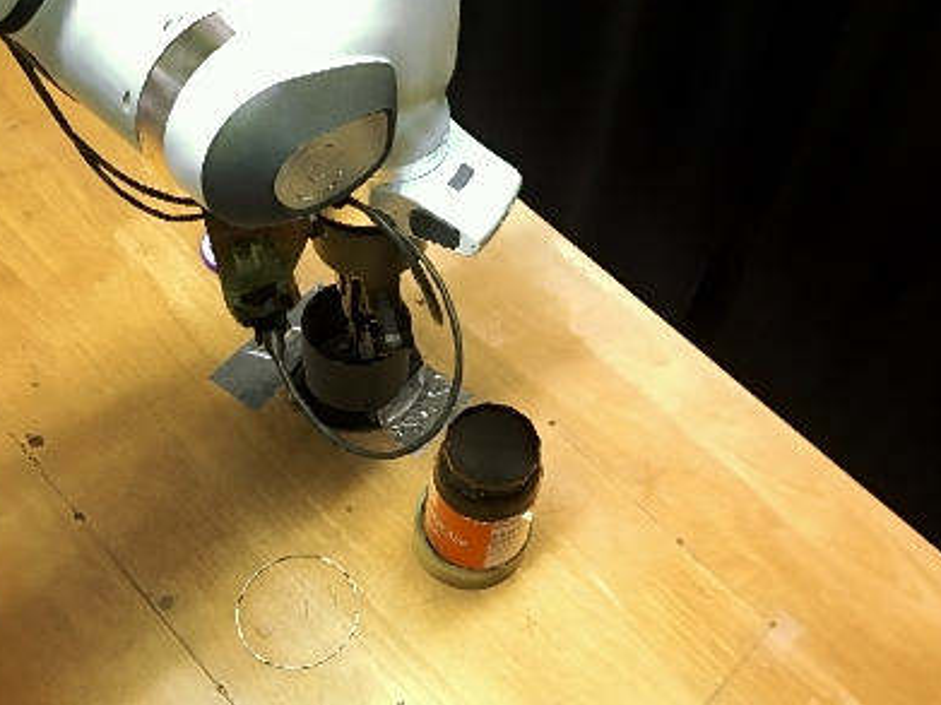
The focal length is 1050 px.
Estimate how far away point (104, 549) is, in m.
0.700
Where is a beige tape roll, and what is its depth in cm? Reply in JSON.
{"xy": [441, 573], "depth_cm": 71.4}
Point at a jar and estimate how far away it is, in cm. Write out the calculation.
Location: (475, 504)
Edge pixels: (430, 475), (538, 497)
Size in the image = √((538 − 430)² + (497 − 475)²) = 110 px
Physical size ≈ 7.0 cm
Distance = focal length × physical size / size in the image = 1050 × 7.0 / 110 = 66.8 cm
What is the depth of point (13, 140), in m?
0.900
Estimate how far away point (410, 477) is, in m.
0.769
